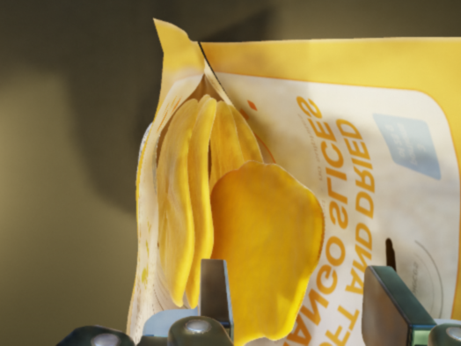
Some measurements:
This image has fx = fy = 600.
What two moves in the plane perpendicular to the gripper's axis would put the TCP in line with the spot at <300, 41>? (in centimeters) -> right 0.4 cm, up 6.8 cm
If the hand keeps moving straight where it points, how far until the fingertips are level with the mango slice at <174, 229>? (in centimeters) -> 6.1 cm
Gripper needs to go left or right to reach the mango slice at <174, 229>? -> left
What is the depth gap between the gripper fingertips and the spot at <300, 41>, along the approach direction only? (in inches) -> 0.9 in
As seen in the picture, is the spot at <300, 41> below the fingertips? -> no
